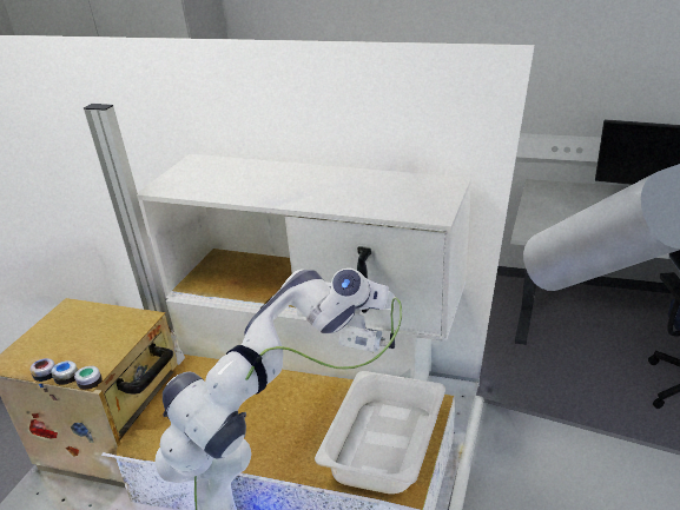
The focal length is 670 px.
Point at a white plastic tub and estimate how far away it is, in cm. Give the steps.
Pixel: (369, 448)
Endpoints: (335, 416), (427, 445)
Span in the image = √((427 - 335)² + (445 - 416)²) = 96 px
Actual span ≈ 29.3 cm
Depth = focal length · actual span / span in the image = 670 · 29.3 / 96 = 204.5 cm
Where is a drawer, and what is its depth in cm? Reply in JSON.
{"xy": [131, 392], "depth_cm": 204.9}
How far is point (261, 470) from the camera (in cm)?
195.9
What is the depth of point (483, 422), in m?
2.354
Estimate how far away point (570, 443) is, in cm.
225.2
